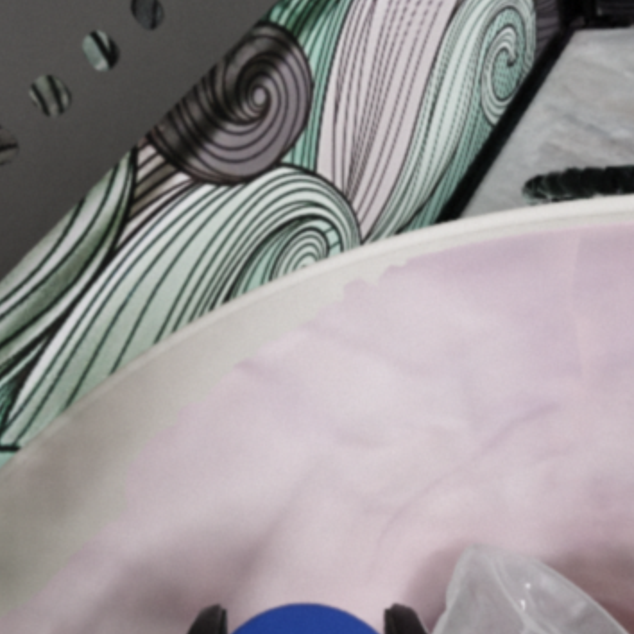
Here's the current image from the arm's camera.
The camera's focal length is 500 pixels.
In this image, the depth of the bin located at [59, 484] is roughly 11 centimetres.
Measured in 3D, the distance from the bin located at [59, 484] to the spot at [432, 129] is 44 centimetres.
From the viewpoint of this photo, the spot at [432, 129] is 46 centimetres away.
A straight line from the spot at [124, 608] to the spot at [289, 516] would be 5 centimetres long.
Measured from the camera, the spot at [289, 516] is 15 centimetres away.
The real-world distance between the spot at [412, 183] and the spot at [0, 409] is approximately 37 centimetres.
